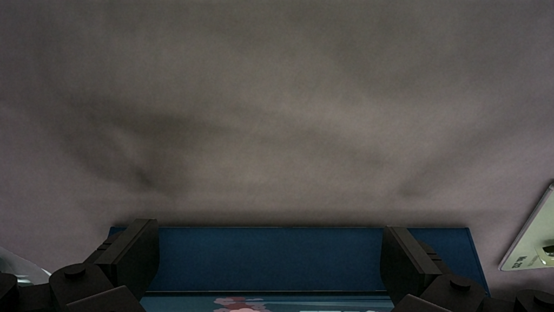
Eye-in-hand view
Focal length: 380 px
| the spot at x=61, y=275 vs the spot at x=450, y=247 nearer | the spot at x=61, y=275 |
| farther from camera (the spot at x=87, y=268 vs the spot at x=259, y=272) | the spot at x=259, y=272 |
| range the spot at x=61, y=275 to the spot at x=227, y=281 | 7.1 cm |
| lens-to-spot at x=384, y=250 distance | 14.1 cm |
